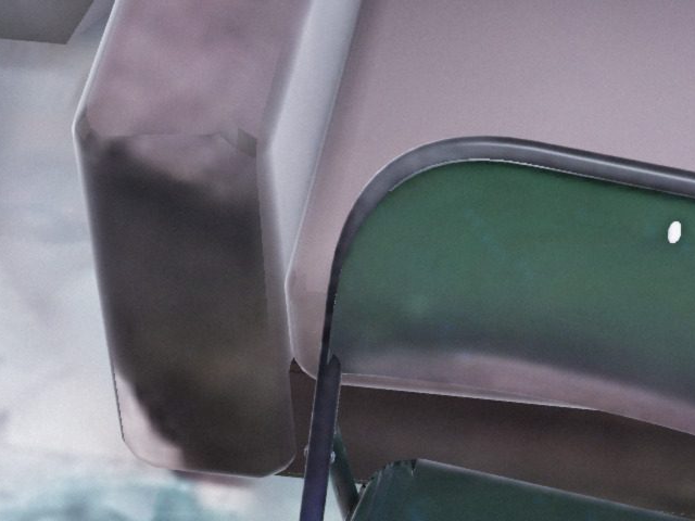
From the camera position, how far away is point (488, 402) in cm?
290.0

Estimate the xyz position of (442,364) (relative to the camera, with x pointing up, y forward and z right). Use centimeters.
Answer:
(-8.5, 245.1, 7.7)

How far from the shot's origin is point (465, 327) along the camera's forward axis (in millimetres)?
2432

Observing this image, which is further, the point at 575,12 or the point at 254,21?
the point at 575,12

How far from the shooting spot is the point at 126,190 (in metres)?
2.735

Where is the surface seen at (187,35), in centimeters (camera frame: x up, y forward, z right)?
(20.7, 276.6, -14.7)

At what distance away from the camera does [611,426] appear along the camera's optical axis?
289.3cm

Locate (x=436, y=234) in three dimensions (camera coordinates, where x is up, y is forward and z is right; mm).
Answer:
(20, 2403, 71)

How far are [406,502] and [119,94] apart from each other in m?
0.465

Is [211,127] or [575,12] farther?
[575,12]

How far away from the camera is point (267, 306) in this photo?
9.303ft

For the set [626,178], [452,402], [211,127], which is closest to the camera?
[626,178]

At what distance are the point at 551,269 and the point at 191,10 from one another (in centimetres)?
55.5

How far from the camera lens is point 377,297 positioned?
242.8 centimetres

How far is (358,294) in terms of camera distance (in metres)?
2.427

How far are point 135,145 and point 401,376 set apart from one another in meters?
0.389

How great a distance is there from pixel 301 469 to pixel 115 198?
0.421 meters

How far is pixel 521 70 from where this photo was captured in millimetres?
2960

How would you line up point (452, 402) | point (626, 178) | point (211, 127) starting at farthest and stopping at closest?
1. point (452, 402)
2. point (211, 127)
3. point (626, 178)

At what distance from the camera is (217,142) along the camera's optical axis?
268.7 cm

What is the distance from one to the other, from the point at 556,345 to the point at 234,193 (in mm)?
421

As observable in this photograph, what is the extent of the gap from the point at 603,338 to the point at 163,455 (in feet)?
2.368

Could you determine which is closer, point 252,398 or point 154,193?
point 154,193
